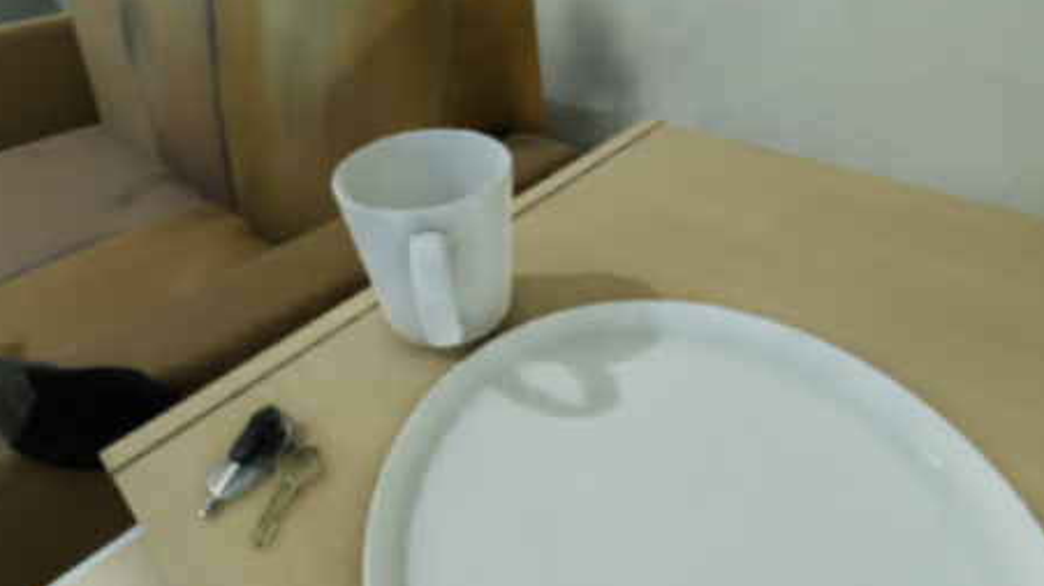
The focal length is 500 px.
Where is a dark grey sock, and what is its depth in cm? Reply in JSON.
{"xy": [70, 425], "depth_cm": 31.4}
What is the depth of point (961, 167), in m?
0.520
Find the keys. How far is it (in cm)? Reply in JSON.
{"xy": [253, 450], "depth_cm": 25.4}
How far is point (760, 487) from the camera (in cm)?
22.6
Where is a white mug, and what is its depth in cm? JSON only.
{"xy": [417, 232], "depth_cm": 23.4}
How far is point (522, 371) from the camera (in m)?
0.284
